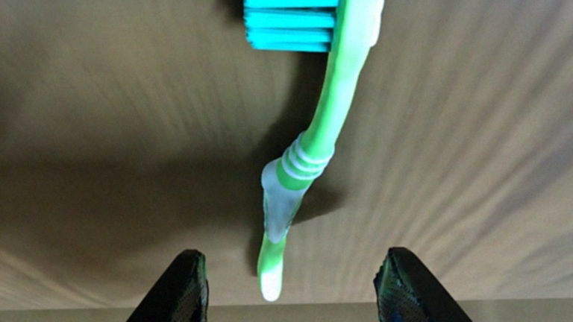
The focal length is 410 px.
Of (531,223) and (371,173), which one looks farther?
(531,223)

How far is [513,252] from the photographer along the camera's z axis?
6.82 inches

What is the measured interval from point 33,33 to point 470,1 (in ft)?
0.23

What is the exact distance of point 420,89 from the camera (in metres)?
0.08

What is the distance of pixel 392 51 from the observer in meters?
0.07

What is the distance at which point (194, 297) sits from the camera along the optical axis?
9.4cm

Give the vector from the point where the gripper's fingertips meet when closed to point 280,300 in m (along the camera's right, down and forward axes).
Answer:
(-0.006, 0.059, 0.137)

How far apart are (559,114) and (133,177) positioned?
0.347 feet

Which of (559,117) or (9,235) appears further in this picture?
(9,235)

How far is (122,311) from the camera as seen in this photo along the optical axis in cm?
26.0

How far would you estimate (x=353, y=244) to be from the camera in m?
0.16

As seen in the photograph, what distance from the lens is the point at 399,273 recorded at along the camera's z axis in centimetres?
9.7

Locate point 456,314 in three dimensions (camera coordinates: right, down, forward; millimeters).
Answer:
(33, 30, 79)

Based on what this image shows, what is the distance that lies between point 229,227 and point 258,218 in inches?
0.53

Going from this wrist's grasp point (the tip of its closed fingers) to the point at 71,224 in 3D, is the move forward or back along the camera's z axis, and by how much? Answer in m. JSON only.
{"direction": "forward", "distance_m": 0.029}

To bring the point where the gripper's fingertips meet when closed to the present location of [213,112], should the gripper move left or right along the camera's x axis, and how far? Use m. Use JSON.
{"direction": "left", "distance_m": 0.018}

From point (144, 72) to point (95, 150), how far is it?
0.111 feet

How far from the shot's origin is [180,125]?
0.09m

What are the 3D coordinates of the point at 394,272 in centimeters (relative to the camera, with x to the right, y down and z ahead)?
(2.6, 2.7, 9.9)

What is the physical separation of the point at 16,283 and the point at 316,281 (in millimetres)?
153

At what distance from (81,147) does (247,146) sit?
0.132 ft

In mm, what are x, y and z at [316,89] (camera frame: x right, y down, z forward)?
(6, -14, 81)

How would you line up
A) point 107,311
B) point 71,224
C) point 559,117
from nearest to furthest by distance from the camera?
point 559,117
point 71,224
point 107,311

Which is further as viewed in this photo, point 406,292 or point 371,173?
point 371,173

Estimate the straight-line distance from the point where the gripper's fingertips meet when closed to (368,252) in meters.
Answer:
0.07

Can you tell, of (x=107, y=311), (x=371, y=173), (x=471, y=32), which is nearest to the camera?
(x=471, y=32)

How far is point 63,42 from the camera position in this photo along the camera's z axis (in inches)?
2.75
